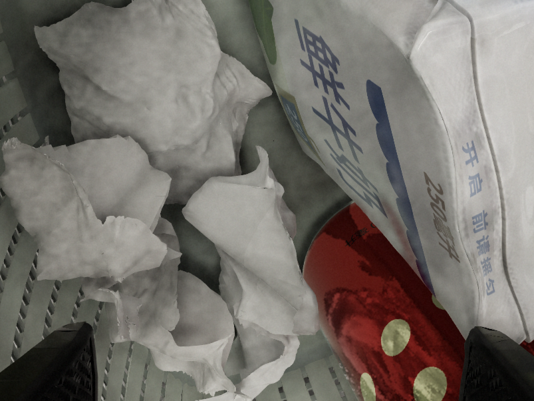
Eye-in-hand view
### What distance lies between the white crumpled tissue at column 104, row 218 and the tips of the gripper, in cm?
roughly 6.3 cm

### Which side of the fingers is the spot at column 315, row 390 on, and how far over, in cm?
Best guess: 1.2 cm to the right.

### Along the approach axis only, how far from the fingertips to the spot at column 315, row 390, in cm?
Still 10.5 cm.

